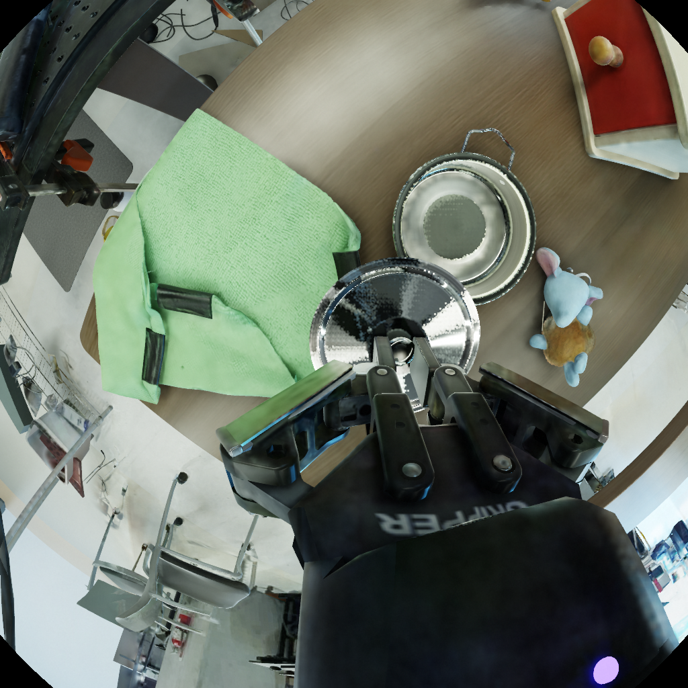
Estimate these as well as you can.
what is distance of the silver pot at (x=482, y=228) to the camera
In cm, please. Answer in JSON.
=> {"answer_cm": 19.9}
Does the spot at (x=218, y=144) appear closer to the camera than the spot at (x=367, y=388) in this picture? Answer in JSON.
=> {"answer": false}
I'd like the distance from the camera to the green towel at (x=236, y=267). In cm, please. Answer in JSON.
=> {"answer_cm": 21.1}
